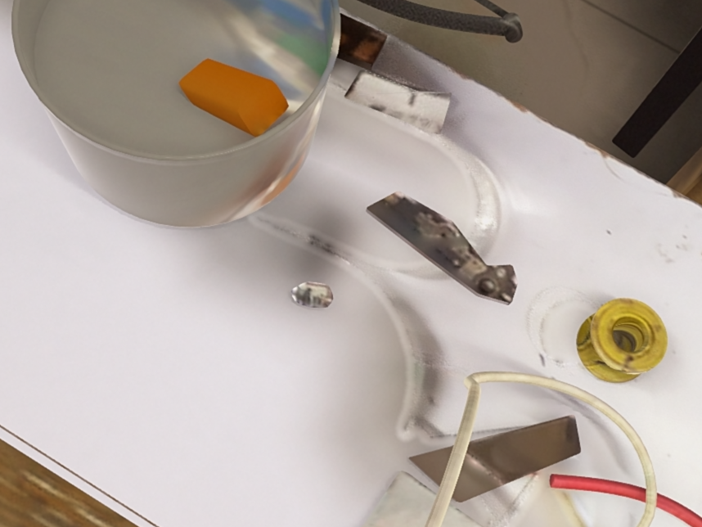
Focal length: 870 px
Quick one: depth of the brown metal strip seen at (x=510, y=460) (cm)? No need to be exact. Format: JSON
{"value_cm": 34}

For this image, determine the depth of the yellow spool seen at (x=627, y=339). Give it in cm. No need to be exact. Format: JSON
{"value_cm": 36}

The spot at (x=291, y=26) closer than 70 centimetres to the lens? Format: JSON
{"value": true}

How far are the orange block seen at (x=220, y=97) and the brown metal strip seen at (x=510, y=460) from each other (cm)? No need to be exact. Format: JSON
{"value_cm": 18}

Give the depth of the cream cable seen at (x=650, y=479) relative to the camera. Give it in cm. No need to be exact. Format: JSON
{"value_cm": 33}

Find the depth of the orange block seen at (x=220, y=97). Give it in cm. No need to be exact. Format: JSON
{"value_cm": 32}

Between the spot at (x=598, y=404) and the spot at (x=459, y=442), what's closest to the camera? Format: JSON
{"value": "spot at (x=459, y=442)"}

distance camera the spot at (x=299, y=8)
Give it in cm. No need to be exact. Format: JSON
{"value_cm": 35}

